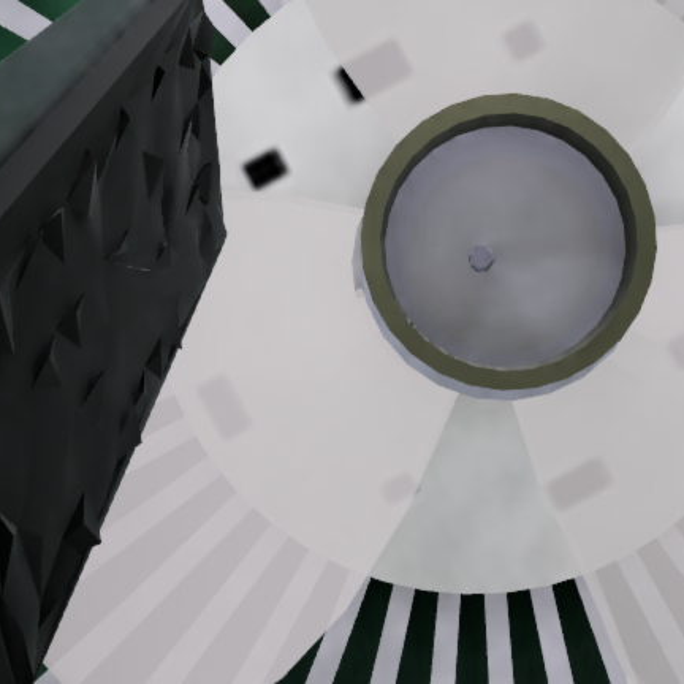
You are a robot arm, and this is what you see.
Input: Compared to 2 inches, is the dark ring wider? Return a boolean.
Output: false
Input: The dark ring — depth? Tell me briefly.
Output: The camera is 4.1 inches from the dark ring.
